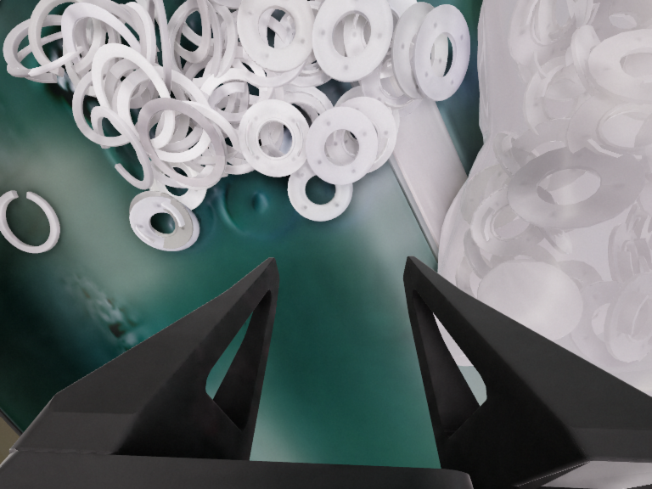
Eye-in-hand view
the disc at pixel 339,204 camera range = 17.2 cm
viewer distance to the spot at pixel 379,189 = 17.6 cm
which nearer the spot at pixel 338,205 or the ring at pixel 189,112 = the ring at pixel 189,112
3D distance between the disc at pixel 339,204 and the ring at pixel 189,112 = 10.3 cm
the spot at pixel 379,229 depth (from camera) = 18.3 cm
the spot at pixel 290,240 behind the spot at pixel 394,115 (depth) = 3.3 cm
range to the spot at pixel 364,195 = 17.8 cm
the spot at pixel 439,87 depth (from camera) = 14.7 cm
